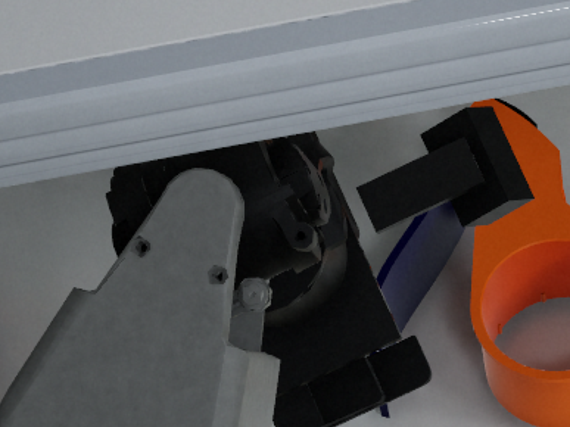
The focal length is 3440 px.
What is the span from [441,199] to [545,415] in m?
0.244

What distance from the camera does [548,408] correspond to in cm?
158.3

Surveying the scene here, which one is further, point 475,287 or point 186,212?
point 475,287

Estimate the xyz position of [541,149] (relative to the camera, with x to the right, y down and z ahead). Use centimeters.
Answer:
(12.1, -3.0, 162.6)

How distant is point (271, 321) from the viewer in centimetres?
137.3

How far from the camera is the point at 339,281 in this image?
4.549 feet

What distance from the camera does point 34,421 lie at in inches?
48.76

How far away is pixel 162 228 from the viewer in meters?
1.237

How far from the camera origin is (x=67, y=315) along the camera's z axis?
4.071 ft

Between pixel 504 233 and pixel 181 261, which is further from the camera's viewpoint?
pixel 504 233

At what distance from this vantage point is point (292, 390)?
140.7 centimetres

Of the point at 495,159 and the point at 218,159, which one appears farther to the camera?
the point at 495,159

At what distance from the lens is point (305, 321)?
4.566 ft

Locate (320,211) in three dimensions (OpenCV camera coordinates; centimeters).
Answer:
(1.3, -0.1, 126.9)

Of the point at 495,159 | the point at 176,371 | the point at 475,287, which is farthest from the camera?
the point at 475,287

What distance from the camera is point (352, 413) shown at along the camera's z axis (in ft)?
4.608

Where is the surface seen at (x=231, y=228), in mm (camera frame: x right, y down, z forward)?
(-19, 6, 1233)

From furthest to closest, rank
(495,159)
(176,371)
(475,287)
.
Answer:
(475,287)
(495,159)
(176,371)

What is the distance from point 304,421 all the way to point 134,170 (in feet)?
0.596

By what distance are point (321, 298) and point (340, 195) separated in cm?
6.4

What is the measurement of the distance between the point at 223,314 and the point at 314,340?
0.534ft

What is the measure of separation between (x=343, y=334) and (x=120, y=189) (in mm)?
163

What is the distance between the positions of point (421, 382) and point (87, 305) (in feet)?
0.705
